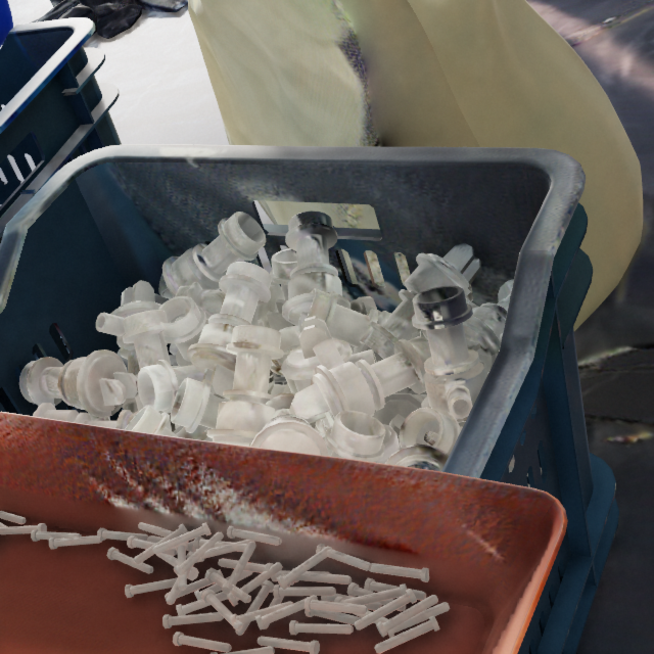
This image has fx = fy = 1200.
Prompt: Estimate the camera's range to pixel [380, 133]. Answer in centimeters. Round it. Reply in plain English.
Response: Approximately 75cm.

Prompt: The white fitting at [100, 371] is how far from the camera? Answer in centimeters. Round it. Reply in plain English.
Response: 69cm.

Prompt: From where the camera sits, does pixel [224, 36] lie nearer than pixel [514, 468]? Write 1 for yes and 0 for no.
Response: 0

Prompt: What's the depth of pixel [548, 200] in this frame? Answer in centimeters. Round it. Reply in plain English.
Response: 60cm.

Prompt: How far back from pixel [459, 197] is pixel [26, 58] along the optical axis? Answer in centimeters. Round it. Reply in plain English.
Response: It's 35cm deeper.

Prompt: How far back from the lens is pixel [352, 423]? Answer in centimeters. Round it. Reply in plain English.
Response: Maybe 61cm.

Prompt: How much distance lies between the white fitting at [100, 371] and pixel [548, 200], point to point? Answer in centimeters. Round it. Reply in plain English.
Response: Around 27cm, point to point.

